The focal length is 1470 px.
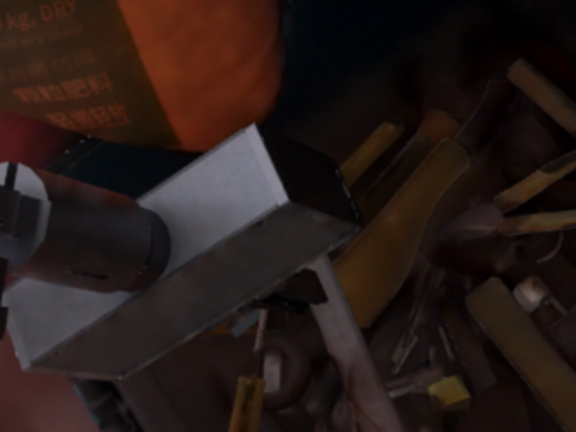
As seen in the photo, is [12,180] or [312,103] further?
[312,103]

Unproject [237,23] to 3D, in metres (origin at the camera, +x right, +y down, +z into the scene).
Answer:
(-0.028, -0.109, 0.833)

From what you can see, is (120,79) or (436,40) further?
(436,40)

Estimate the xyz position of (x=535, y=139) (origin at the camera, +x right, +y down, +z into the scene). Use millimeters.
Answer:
(162, -50, 959)

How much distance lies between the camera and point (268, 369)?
3.056 ft

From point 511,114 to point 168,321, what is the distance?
0.335 m

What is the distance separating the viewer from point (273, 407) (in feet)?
3.032

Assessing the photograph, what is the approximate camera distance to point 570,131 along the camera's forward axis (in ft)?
3.094

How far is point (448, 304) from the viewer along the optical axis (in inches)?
36.41

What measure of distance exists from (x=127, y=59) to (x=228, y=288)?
157 mm

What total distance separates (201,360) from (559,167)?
0.263 metres

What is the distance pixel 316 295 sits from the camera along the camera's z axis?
83.8cm

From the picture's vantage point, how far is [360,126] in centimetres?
99.7

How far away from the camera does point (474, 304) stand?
0.908 meters

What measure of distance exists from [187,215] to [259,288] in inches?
3.08

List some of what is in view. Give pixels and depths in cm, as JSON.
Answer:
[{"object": "yellow tool handle", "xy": [390, 247], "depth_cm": 92.1}, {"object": "yellow handled pliers", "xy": [479, 230], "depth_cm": 92.5}]

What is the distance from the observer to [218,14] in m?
0.821

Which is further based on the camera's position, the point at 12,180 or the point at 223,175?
the point at 223,175
